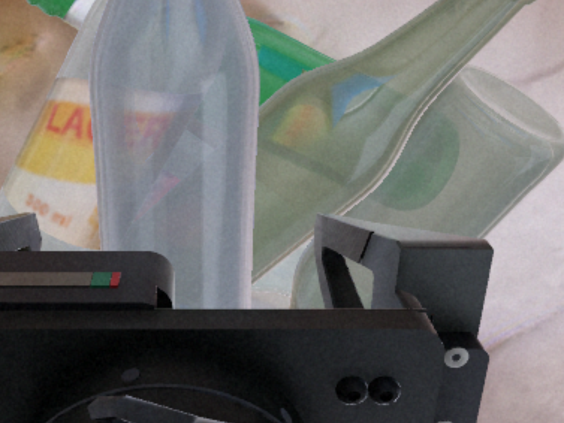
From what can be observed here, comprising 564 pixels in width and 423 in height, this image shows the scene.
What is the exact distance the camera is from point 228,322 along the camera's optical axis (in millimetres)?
119

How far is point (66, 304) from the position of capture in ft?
0.39

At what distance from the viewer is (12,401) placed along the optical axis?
0.389 ft

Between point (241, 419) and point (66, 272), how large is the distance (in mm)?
46

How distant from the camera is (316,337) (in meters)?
0.12

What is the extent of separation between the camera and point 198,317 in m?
0.12

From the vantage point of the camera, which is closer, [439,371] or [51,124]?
[439,371]

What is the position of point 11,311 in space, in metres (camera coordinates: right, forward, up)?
(-0.051, 0.117, -0.019)

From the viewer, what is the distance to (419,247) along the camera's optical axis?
147mm

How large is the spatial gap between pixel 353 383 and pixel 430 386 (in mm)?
15

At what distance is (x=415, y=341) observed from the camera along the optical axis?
0.405 ft

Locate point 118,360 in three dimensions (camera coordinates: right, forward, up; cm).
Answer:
(-2.9, 11.5, -2.7)

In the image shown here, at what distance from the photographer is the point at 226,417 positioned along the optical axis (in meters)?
0.11

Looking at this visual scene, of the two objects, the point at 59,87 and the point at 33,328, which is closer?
the point at 33,328

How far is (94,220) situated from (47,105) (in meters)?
0.06

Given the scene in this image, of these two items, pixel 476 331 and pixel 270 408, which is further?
pixel 476 331
